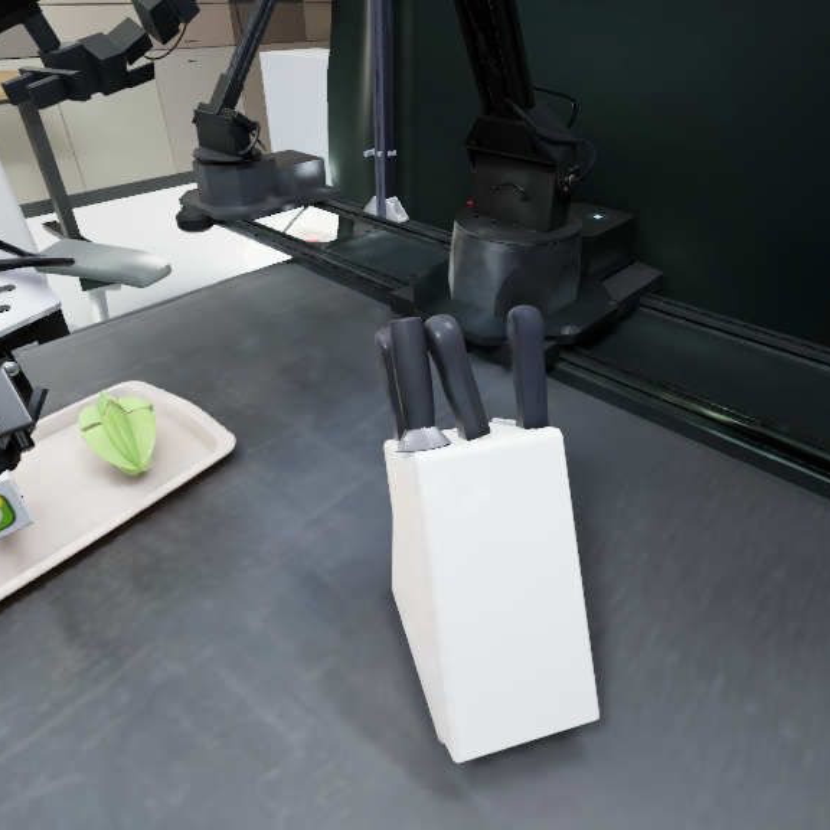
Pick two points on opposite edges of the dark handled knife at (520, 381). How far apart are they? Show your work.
Real span ≈ 5.5 cm
Endpoints: (520, 305), (520, 427)
Span in pixels = 427 - 305 = 122 px
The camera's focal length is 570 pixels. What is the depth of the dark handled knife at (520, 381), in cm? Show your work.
Depth = focal length × real span / span in pixels = 570 × 5.5 / 122 = 25.7 cm
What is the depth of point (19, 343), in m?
0.288
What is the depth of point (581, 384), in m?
0.525
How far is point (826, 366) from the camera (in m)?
0.539
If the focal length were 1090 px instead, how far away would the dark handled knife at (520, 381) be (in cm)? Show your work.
Depth = focal length × real span / span in pixels = 1090 × 5.5 / 122 = 49.1 cm
